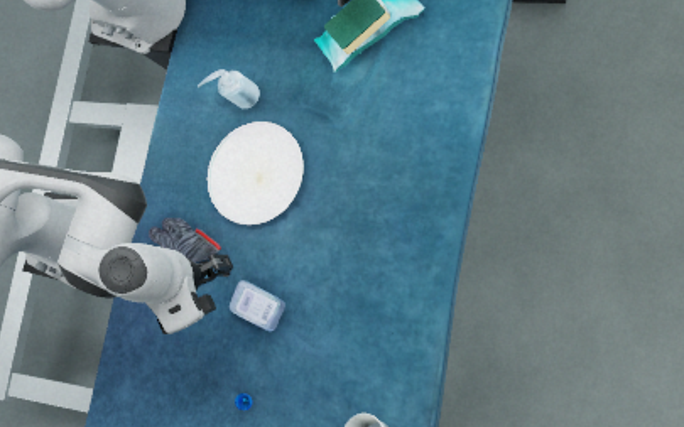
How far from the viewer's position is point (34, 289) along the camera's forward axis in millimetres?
3060

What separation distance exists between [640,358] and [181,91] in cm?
114.8

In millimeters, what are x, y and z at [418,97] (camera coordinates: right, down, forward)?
(138, -212, 2142)

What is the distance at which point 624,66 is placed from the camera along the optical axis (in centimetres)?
276.0

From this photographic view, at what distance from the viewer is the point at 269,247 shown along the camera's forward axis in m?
2.187

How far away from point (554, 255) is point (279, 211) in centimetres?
81.7

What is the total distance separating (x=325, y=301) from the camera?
2.121 meters

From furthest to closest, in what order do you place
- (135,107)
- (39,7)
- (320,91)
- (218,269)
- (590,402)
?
(135,107) → (590,402) → (320,91) → (39,7) → (218,269)

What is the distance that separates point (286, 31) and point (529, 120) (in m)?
0.782

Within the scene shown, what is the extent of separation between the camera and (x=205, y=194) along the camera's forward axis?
7.432 feet

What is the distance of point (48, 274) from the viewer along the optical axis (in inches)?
92.33

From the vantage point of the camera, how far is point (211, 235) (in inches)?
88.17

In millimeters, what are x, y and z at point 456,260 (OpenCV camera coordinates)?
(198, 81, 2046)

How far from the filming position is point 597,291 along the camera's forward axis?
2668 millimetres

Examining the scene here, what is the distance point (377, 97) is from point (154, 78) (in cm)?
124.4

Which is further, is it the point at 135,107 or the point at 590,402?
the point at 135,107

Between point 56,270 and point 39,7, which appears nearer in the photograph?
point 39,7
